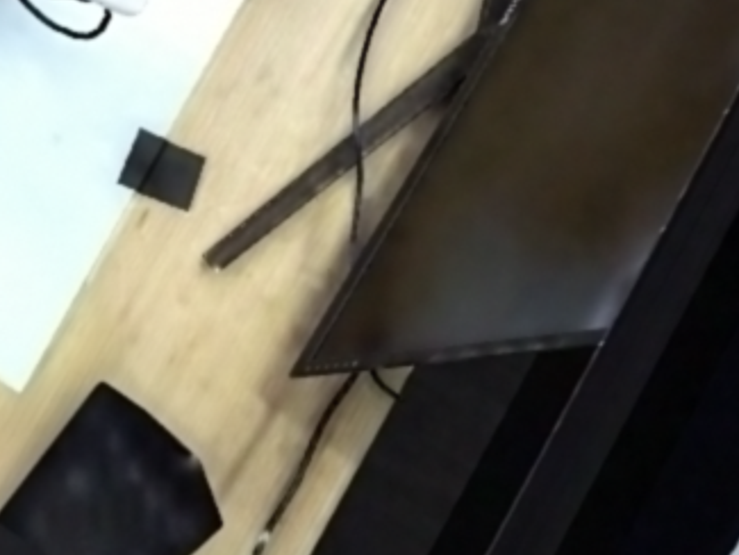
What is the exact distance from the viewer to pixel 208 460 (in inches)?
175.63

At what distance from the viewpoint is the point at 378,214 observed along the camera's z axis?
4560mm

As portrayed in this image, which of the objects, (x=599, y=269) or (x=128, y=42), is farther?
(x=128, y=42)

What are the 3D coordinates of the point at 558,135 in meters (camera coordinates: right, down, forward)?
(0.141, -0.106, 4.352)

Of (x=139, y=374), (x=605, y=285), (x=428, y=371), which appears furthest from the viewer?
(x=428, y=371)

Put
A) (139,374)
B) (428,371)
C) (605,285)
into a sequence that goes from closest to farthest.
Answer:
(605,285) → (139,374) → (428,371)

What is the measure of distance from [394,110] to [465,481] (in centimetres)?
87.3

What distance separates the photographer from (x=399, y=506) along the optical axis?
5.347 meters

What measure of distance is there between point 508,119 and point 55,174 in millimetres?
350

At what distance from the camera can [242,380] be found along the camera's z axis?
4.486 metres

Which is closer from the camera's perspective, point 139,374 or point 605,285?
point 605,285

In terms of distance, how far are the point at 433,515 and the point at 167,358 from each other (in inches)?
36.73

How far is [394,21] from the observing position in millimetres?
4599

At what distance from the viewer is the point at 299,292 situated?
4.520m

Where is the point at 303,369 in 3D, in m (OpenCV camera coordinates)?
(-0.050, 0.070, 4.410)

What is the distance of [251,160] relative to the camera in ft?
14.849

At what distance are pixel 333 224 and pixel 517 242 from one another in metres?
0.291

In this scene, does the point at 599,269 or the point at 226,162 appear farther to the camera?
the point at 226,162

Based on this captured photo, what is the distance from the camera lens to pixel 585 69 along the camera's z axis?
14.407 ft

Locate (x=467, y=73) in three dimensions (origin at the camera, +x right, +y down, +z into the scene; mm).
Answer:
(77, -161, 4601)

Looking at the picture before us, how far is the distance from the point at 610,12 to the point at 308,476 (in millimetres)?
429

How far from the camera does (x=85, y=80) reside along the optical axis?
4.480 metres

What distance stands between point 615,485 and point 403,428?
0.219 meters
